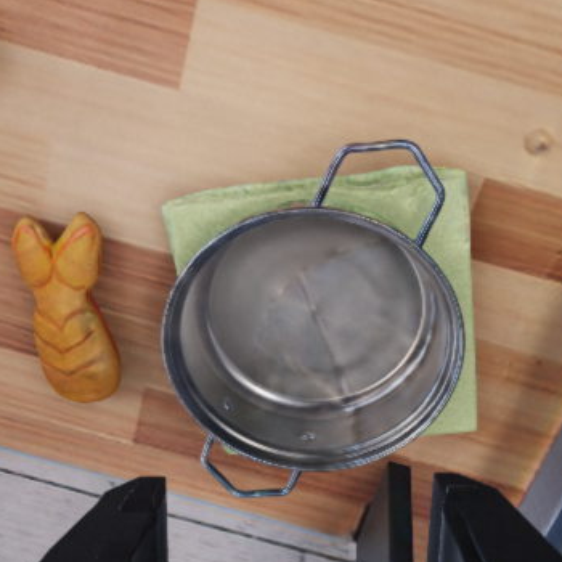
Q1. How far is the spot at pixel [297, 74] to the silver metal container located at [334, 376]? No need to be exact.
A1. about 0.11 m

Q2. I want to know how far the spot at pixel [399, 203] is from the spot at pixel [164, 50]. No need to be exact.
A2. about 0.09 m

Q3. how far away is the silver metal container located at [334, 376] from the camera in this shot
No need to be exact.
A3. about 0.29 m

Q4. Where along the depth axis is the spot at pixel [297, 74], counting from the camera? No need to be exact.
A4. about 0.25 m

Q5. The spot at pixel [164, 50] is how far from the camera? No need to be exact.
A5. about 0.25 m

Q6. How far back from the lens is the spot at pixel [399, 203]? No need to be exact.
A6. about 0.26 m

